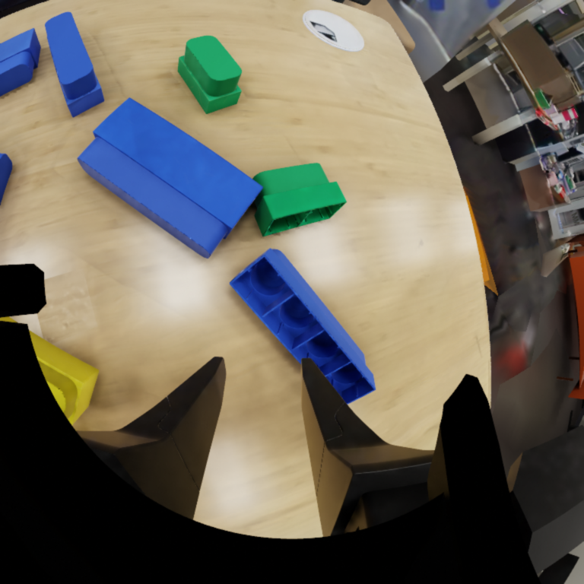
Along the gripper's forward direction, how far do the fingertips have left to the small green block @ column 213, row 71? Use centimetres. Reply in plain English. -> 12.5 cm in the pointing direction.
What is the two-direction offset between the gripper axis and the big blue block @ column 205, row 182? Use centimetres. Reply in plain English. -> It's 4.3 cm left and 7.3 cm up in the gripper's frame.
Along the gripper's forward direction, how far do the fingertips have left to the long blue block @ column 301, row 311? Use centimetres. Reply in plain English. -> 10.0 cm in the pointing direction.
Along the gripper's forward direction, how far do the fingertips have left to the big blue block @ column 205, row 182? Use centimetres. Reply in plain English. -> 8.9 cm in the pointing direction.
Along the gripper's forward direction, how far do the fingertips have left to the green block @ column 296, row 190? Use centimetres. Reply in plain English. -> 11.2 cm in the pointing direction.
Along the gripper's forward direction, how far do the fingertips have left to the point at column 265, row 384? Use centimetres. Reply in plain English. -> 6.7 cm in the pointing direction.
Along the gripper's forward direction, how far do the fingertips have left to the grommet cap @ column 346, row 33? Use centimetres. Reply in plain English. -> 29.6 cm in the pointing direction.
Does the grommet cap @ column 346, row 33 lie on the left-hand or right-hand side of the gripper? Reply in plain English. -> Easy: right.
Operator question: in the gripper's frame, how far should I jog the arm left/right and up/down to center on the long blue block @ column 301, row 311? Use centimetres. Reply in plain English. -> Move 2.0 cm right and 2.7 cm down.
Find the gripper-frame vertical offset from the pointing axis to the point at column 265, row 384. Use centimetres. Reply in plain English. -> The up/down move of the end effector in its own frame that lines it up with the point at column 265, row 384 is 7.3 cm down.
